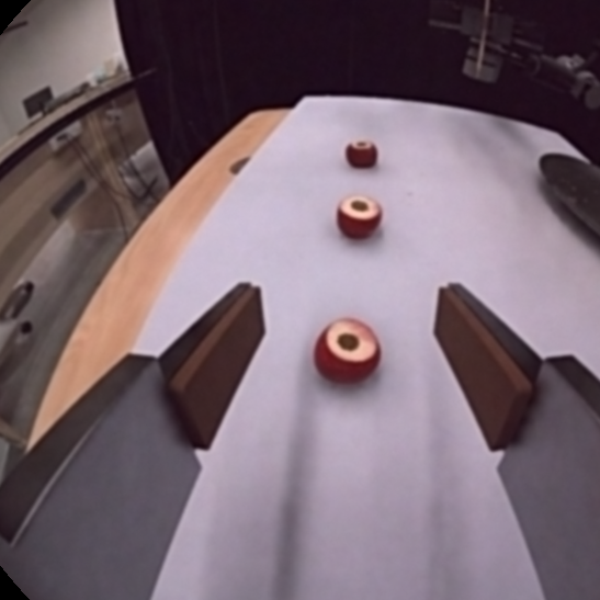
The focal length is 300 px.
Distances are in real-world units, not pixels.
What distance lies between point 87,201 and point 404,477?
178.4 centimetres

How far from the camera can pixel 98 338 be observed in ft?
0.631

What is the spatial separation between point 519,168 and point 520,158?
3.9 cm

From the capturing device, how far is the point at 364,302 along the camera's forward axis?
6.21 inches

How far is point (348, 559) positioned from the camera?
8.3 centimetres

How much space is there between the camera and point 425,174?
239mm

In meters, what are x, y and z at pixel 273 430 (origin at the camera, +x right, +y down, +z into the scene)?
(-0.013, 0.056, 0.121)

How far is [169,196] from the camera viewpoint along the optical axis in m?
0.306

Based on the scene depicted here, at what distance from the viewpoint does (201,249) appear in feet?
0.660

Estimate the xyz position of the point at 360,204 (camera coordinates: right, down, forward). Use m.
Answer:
(0.039, -0.063, 0.187)

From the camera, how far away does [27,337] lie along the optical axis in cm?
102.4

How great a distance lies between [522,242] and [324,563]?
0.761 feet

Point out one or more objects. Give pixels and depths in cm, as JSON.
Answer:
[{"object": "red cored fruit", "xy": [348, 363], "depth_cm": 11.8}]

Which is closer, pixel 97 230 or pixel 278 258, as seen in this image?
pixel 278 258

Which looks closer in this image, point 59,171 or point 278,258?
point 278,258

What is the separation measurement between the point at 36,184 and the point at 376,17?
57.61 inches

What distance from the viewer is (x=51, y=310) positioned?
3.622ft

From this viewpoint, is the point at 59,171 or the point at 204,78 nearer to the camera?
the point at 59,171
